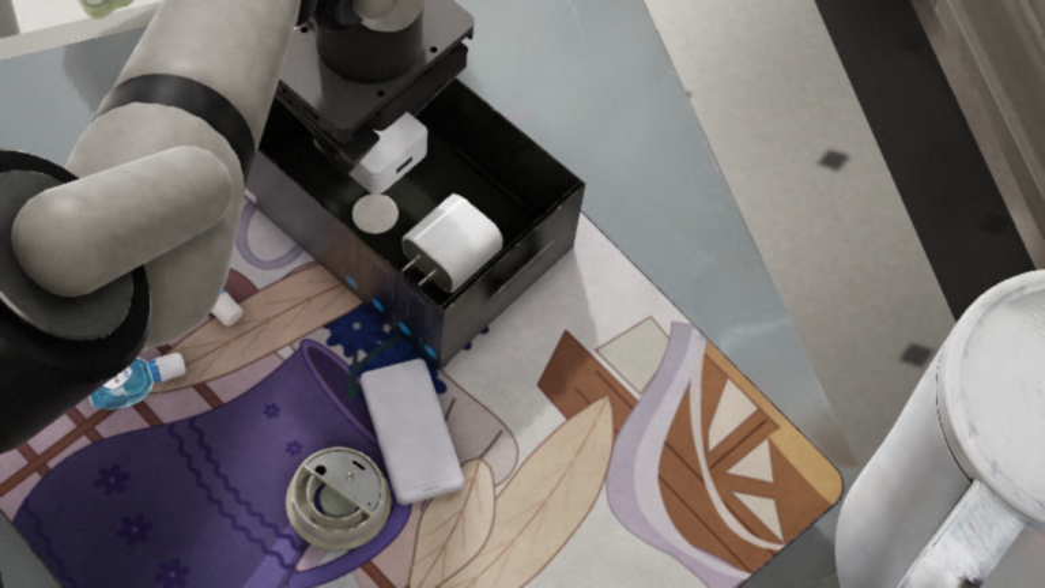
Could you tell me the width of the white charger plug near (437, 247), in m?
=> 0.049 metres
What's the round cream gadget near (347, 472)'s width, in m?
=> 0.057 metres
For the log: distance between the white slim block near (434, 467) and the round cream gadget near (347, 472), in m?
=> 0.050 metres
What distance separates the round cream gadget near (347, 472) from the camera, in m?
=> 1.043 metres
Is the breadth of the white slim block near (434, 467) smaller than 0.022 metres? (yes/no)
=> no
